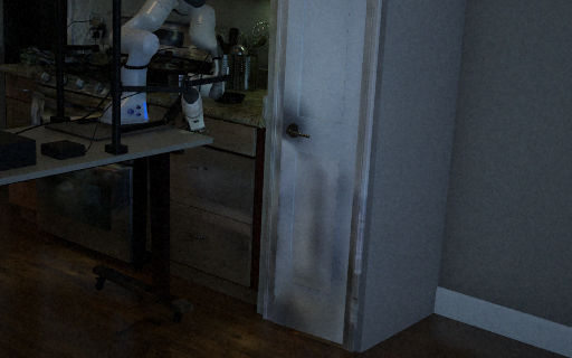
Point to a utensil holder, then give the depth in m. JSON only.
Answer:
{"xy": [237, 86], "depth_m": 4.635}

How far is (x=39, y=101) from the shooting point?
4707 mm

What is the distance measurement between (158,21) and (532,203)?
5.849ft

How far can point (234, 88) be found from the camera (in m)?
4.666

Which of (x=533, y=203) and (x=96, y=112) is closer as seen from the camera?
(x=533, y=203)

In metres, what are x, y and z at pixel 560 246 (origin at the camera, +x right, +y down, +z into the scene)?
(1.164, 0.287, 3.882)

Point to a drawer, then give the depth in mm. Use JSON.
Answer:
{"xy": [221, 245], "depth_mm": 4254}

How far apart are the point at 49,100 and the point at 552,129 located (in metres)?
2.459

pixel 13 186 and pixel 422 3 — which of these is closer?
pixel 422 3

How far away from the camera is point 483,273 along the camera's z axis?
13.576 ft

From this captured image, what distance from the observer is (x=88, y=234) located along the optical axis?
475.2 centimetres

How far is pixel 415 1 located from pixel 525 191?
0.968 meters

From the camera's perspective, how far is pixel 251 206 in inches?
161.02

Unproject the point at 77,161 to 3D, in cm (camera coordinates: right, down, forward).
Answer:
(-76.3, -6.3, 334.8)

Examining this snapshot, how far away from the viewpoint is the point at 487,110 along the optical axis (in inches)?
157.04

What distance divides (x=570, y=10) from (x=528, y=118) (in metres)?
0.475

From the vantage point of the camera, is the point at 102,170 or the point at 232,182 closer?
the point at 232,182

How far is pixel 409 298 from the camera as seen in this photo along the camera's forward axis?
4.101 m

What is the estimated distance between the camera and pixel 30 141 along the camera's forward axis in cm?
322.1
